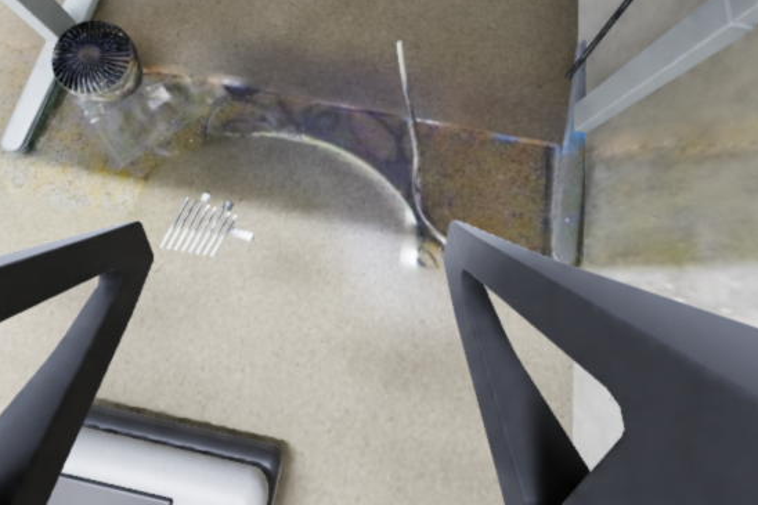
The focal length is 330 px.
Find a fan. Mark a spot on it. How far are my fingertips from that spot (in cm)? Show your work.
Where the fingertips would meet: at (296, 239), depth ≈ 9.9 cm
Fan: at (115, 75), depth ≈ 85.0 cm
Ahead = object depth - fingertip depth = 85.0 - 9.9 = 75.1 cm
Right of the fingertips ≈ -57.3 cm
Down from the fingertips ≈ -34.7 cm
Total distance = sqrt(ahead^2 + right^2 + down^2) = sqrt(75.1^2 + (-57.3)^2 + (-34.7)^2) = 100.6 cm
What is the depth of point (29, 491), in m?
0.06
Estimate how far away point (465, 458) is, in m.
0.70
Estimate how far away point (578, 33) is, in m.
0.98
